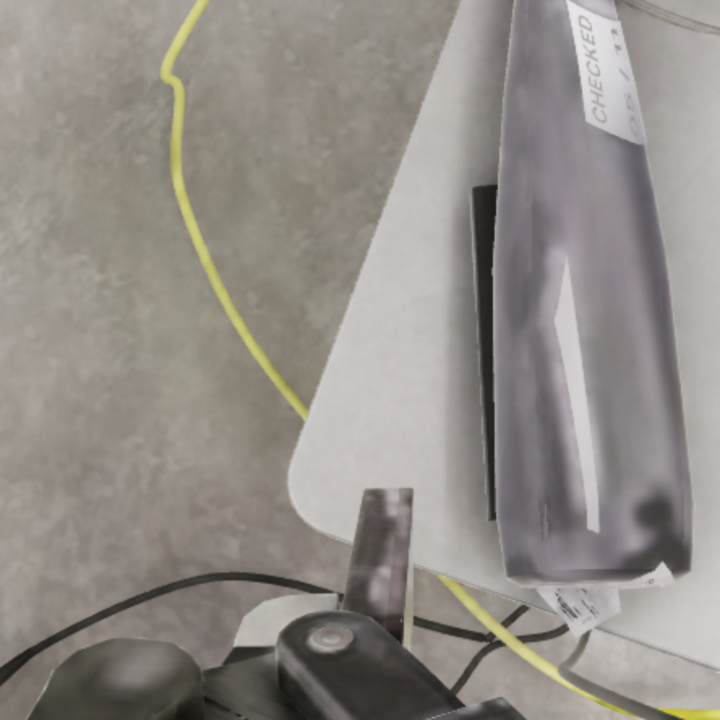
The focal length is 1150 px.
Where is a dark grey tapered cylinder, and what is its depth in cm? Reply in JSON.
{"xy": [561, 347], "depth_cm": 27.8}
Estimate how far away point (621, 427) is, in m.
0.277
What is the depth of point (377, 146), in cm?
113.4
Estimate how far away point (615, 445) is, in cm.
27.5
